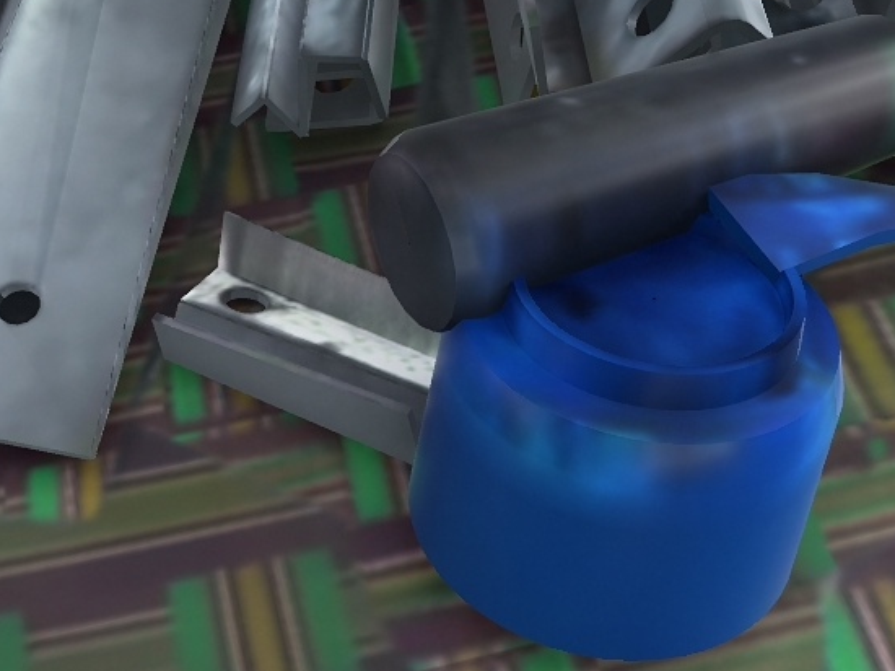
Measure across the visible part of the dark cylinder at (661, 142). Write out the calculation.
Real span ≈ 2.8 cm
Opposite edges: (636, 71), (690, 226)
Apparent span = √((690 - 636)² + (226 - 71)²) = 164 px
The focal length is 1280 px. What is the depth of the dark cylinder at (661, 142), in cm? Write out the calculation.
Distance from the camera = focal length · real span / apparent span = 1280 · 2.8 / 164 = 21.9 cm
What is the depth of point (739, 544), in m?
0.202
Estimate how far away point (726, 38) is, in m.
0.257
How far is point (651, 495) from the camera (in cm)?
19.3
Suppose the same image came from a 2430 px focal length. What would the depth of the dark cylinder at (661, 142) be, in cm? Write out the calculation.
Distance from the camera = focal length · real span / apparent span = 2430 · 2.8 / 164 = 41.5 cm
